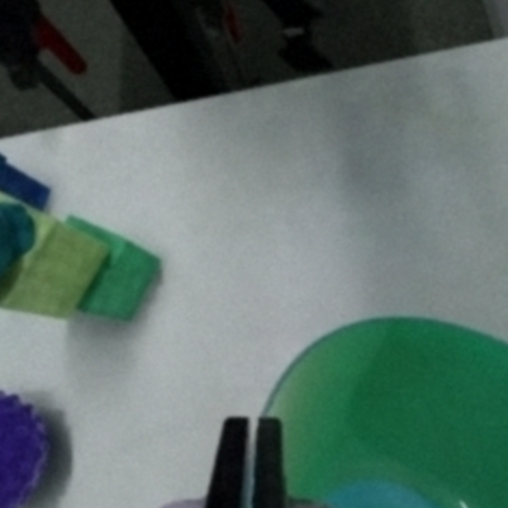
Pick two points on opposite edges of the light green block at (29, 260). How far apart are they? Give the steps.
True size ~ 5.4 cm
Opposite edges: (5, 310), (50, 217)
Size in the image = sqrt((50 - 5)**2 + (310 - 217)**2) = 103 px
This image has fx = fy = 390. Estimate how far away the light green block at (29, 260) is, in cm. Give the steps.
Distance from the camera = focal length * true size / size in the image = 390 * 5.4 / 103 = 20.4 cm
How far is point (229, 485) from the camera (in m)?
0.08
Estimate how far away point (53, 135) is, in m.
0.38
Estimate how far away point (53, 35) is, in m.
0.40
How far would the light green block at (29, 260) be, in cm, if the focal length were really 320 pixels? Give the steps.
Distance from the camera = focal length * true size / size in the image = 320 * 5.4 / 103 = 16.8 cm
